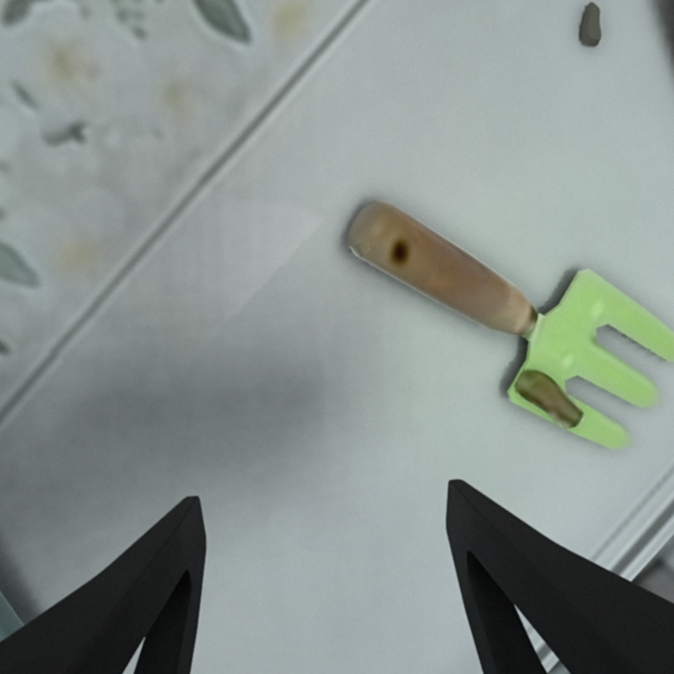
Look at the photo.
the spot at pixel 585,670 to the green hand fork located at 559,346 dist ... 175 mm
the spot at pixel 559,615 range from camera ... 67 mm
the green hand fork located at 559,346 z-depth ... 219 mm
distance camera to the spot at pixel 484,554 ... 91 mm
